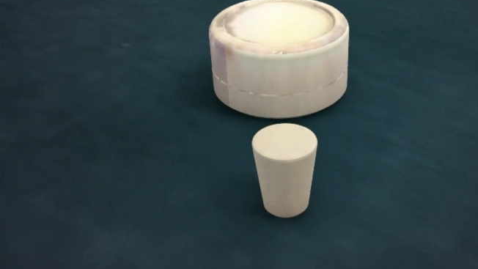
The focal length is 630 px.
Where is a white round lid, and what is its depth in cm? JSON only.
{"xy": [309, 40], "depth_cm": 24.9}
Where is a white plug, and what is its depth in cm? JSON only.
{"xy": [294, 162], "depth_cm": 19.2}
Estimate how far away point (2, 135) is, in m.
0.254
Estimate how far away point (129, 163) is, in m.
0.235
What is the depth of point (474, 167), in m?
0.229
